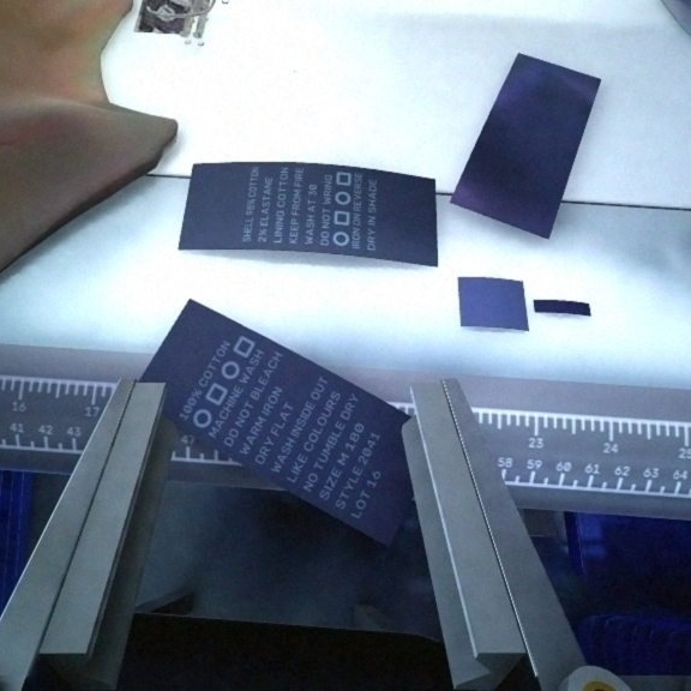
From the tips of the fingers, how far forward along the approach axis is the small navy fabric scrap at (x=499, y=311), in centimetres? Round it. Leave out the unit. 4
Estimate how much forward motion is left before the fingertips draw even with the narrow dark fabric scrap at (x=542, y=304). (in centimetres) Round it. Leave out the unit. 5
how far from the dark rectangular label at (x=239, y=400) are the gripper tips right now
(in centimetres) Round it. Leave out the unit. 3
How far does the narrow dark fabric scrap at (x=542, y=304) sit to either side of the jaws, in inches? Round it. right 4
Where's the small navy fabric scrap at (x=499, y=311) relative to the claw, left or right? right
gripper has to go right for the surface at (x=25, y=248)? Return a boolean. false
